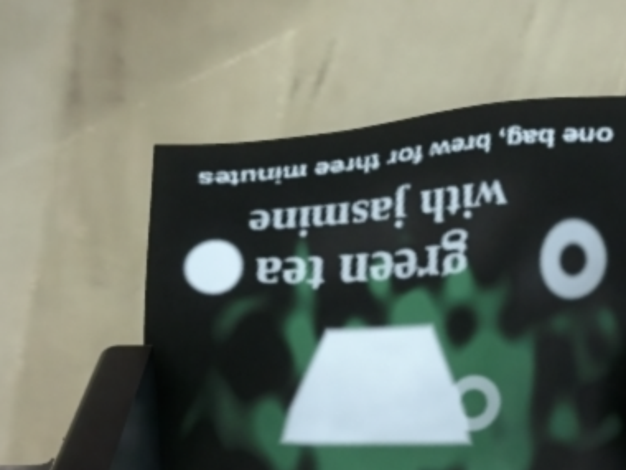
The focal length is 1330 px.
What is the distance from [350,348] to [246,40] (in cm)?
10.8

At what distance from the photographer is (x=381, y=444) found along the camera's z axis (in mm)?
167

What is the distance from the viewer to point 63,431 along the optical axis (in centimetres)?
29.2

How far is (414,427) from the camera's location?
0.545 ft

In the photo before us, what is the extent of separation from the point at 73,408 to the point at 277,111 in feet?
0.265

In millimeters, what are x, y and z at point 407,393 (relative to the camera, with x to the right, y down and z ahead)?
(12, 19, 164)

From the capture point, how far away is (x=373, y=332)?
161 millimetres

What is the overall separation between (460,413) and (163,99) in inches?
4.61

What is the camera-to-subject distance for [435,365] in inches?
6.40

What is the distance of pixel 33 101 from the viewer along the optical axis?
10.25 inches

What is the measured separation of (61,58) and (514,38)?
88mm

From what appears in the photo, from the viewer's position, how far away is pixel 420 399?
0.540 ft

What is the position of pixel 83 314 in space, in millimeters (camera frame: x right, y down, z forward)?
(-48, 16, 280)

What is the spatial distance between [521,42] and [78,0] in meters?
0.086

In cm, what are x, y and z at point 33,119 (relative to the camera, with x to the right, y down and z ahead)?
(-5.5, -2.3, 26.2)

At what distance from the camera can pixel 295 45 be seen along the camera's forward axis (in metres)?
0.256

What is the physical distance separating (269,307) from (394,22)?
4.24 inches

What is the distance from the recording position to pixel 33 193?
26.9 cm
